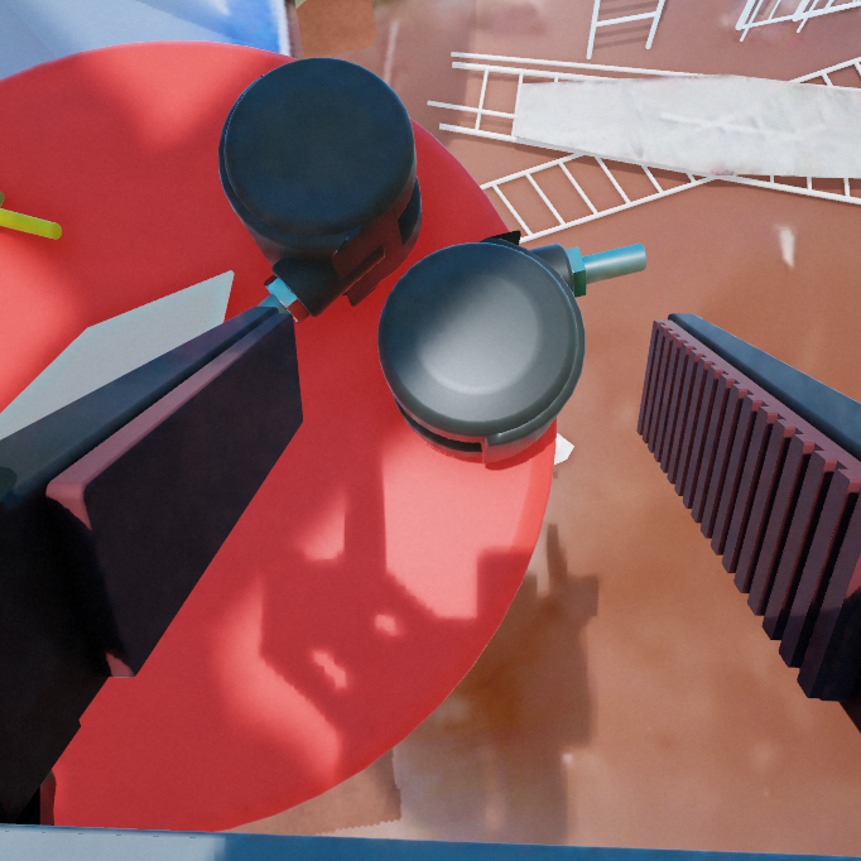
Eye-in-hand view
Prompt: I'm teleoperating. How do I nudge the gripper in its own frame to get to the caster at <476, 313>? Answer in a sentence.
Response: Shift 0.001 meters to the right, 0.003 meters up and 0.034 meters forward.

Prompt: I'm teleoperating. How do I nudge the gripper in its own frame to get to the point at <450, 456>? Answer in a sentence.
Response: Shift 0.005 meters to the left, 0.045 meters down and 0.056 meters forward.

Prompt: I'm teleoperating. How do I nudge the gripper in its own frame to get to the point at <309, 561>? Answer in a sentence.
Response: Shift 0.047 meters to the left, 0.072 meters down and 0.038 meters forward.

